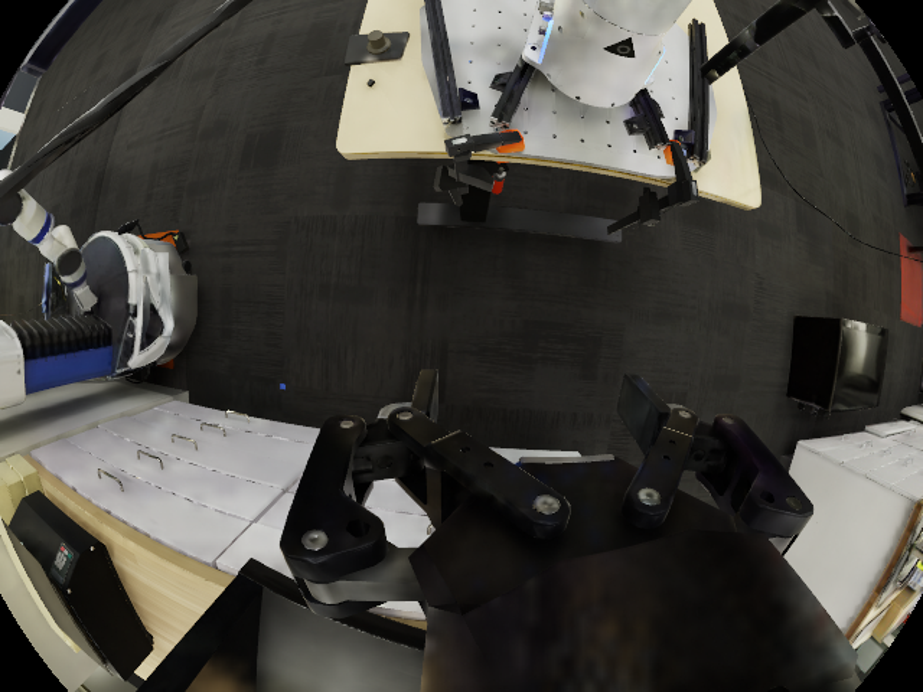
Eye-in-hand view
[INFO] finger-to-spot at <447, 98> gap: 0.421 m
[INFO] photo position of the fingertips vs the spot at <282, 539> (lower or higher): higher
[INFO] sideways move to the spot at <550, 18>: 0.070 m to the right
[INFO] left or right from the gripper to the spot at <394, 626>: left
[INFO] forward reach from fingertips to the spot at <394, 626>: 0.051 m
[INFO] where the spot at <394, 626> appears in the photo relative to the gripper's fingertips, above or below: below
